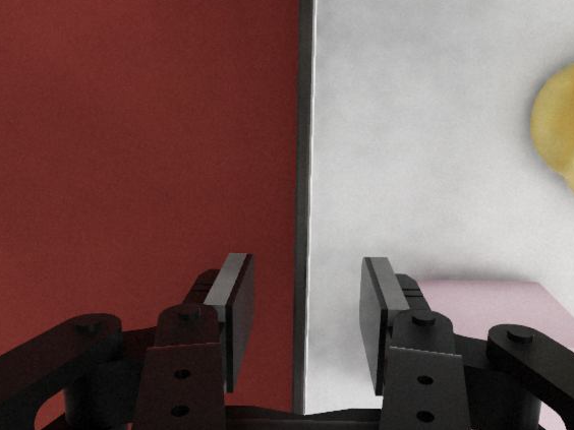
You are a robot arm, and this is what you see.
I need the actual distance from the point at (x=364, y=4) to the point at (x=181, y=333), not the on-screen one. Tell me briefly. About 12.2 cm apart.
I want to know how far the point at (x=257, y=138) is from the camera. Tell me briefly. Approximately 19.1 cm.
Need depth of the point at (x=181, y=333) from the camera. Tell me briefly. It's 10.6 cm away.
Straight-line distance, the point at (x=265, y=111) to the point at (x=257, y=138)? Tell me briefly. I'd say 1.0 cm.
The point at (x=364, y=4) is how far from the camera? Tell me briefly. 17.3 cm from the camera.
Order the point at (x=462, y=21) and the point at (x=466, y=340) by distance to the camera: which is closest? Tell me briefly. Looks like the point at (x=466, y=340).
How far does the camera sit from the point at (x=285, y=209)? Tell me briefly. Roughly 19.8 cm from the viewpoint.
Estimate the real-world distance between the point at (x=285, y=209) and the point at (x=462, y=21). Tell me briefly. About 8.8 cm apart.
